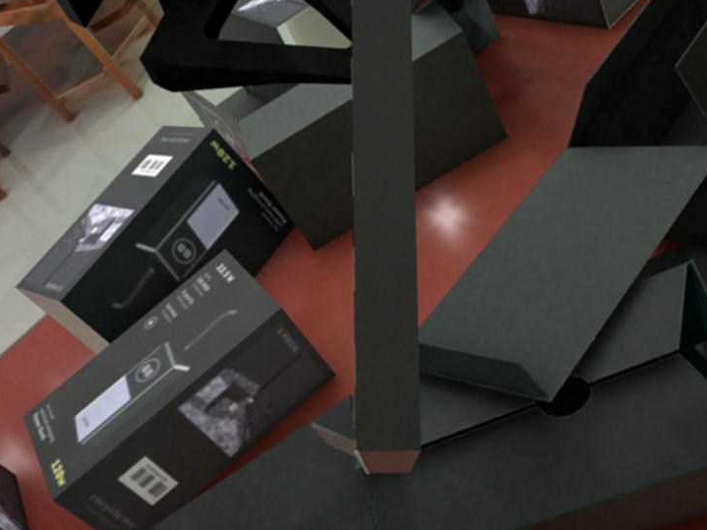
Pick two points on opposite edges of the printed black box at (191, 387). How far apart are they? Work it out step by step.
Physical size ≈ 17.8 cm
Edges: (54, 501), (284, 311)
Size in pixels = sqrt((284 - 54)^2 + (501 - 311)^2) = 298 px
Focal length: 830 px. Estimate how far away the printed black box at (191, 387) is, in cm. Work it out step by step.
Distance from the camera = focal length * physical size / size in pixels = 830 * 17.8 / 298 = 49.6 cm
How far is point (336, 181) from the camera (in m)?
0.622
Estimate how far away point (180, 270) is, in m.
0.629
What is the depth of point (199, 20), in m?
0.262
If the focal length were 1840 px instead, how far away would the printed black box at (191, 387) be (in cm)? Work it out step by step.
Distance from the camera = focal length * physical size / size in pixels = 1840 * 17.8 / 298 = 109.9 cm
